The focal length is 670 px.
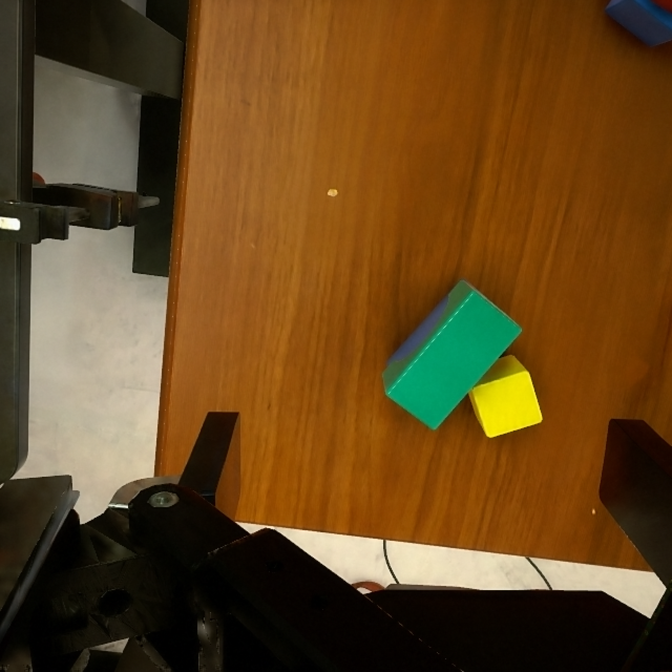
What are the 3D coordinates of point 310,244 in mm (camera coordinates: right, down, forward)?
(-13, -46, 339)

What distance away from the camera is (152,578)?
0.349ft

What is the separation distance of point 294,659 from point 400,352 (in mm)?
272

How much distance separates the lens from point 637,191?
333 mm

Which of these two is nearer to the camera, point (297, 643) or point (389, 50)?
point (297, 643)

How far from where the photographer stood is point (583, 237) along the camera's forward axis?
1.111 feet

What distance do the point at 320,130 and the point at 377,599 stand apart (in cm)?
27.0

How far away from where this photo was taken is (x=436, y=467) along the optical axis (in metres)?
0.37

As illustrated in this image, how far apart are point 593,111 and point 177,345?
0.778 feet

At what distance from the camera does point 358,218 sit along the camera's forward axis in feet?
1.10

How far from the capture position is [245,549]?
91mm

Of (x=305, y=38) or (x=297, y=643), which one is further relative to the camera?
(x=305, y=38)

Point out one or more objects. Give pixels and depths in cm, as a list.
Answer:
- yellow cube [503, 411]: 33.0 cm

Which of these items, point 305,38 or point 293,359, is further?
point 293,359

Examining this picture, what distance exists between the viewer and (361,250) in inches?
13.40

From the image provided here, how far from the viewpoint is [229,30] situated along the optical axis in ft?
1.03

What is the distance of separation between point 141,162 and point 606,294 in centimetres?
83.8

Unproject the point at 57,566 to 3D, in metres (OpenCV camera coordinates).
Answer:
(-0.041, 0.033, 0.098)
